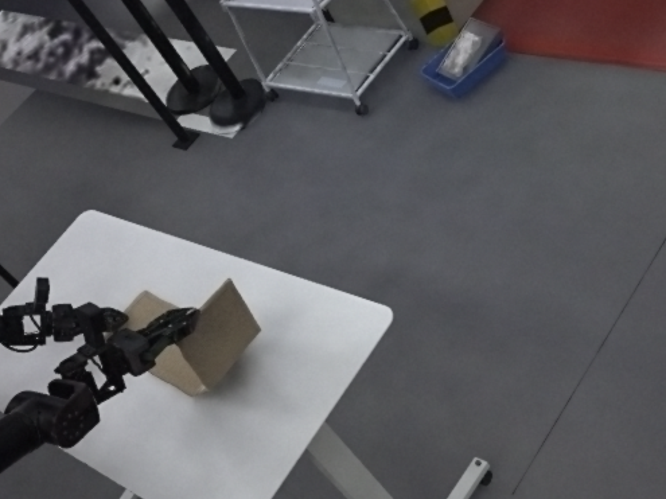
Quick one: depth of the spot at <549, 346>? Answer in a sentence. The camera is 290cm from the spot at <549, 346>.
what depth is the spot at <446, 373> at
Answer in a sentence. The camera is 301cm from the spot at <446, 373>.
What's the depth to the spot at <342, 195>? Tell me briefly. Around 375cm.
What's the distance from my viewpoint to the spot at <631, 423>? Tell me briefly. Approximately 263cm.
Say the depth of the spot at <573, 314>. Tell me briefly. Maybe 294cm.
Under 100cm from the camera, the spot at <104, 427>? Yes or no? no
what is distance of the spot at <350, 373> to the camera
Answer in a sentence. It's 211cm away.
